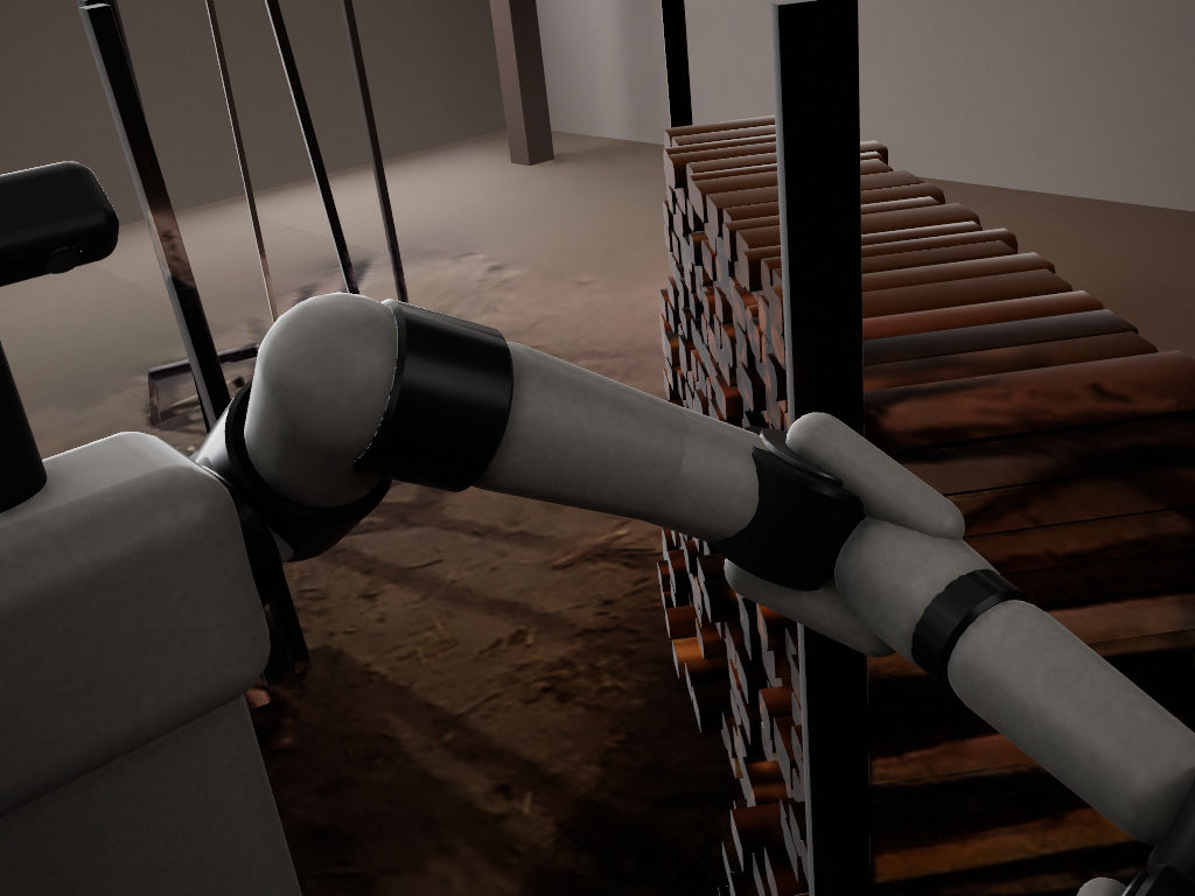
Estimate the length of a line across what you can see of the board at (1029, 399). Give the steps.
Real size ≈ 6.3 cm
Opposite edges: (1026, 369), (1034, 436)
Size in pixels = √((1034 - 1026)² + (436 - 369)²) = 67 px
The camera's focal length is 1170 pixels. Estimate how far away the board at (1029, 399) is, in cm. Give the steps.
Depth = focal length × real size / size in pixels = 1170 × 6.3 / 67 = 110.0 cm
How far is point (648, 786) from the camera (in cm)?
222.0
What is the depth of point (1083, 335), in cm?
112.4
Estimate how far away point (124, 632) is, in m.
0.54
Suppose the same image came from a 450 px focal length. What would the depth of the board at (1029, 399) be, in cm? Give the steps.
Depth = focal length × real size / size in pixels = 450 × 6.3 / 67 = 42.3 cm
